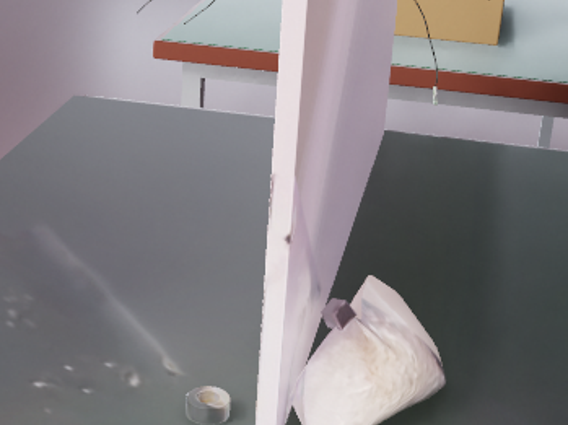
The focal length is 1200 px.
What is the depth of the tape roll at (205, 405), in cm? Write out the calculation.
Actual size ≈ 4.0 cm
Endpoints: (185, 405), (229, 405)
Size in pixels = 229 − 185 = 44 px
Depth = focal length × actual size ÷ size in pixels = 1200 × 4.0 ÷ 44 = 109.1 cm
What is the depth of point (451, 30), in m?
2.546
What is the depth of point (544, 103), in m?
2.381
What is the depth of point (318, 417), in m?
1.084
